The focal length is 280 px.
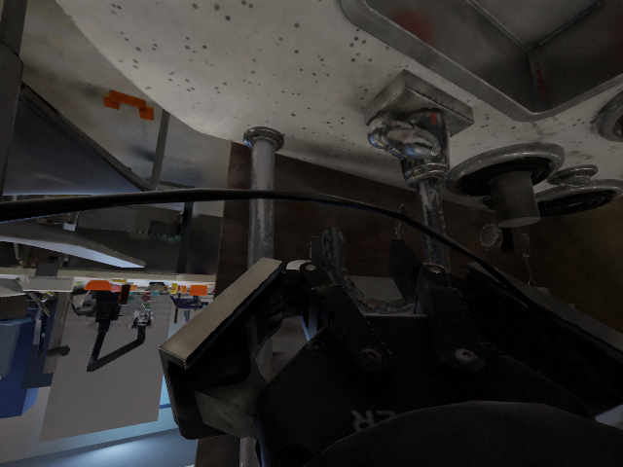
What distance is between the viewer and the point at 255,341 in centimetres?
10.1

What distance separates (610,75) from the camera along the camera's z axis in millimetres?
226

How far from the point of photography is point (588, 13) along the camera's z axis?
0.781 feet

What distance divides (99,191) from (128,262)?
0.357m

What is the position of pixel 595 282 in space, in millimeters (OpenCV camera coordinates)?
(497, 86, 483)

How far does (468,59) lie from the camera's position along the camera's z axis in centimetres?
21.9

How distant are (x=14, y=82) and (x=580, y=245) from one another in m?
0.946

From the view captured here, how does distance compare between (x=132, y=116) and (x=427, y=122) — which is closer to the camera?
(x=427, y=122)

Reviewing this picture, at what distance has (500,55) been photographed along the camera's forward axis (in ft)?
0.808

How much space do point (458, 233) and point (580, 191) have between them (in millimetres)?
177

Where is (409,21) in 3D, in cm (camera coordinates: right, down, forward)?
(6.7, -14.4, 18.8)

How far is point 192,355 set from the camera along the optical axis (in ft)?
0.231

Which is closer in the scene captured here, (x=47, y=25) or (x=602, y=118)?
(x=602, y=118)

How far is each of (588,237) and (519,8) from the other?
461 mm

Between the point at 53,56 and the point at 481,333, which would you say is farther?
the point at 53,56

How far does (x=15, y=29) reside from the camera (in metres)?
0.387

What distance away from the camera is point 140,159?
4.596ft
